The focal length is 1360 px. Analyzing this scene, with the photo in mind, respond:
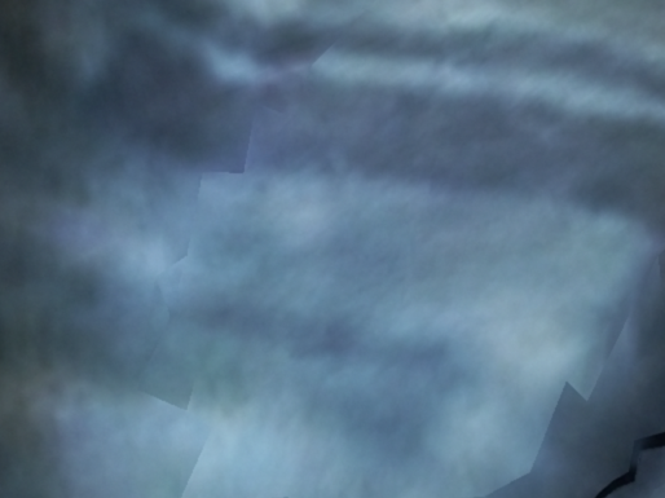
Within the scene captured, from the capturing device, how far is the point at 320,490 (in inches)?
3.40

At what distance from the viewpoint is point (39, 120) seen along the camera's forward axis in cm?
9.9

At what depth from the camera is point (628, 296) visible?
0.08 meters

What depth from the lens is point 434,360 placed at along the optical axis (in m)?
0.09

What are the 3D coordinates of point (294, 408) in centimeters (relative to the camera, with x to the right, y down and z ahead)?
(-0.3, 1.1, 9.0)

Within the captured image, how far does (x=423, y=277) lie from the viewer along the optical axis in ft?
0.30

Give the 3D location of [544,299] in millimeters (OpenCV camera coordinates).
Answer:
(13, 3, 85)

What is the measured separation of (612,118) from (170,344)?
3.4 cm

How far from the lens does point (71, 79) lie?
0.332 ft

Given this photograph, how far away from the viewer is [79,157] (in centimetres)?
10.0

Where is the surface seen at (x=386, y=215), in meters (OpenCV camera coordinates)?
(0.004, -0.002, 0.096)

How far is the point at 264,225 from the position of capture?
3.95 inches

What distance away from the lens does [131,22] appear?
0.340 feet

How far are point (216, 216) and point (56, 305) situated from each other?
1.4 centimetres
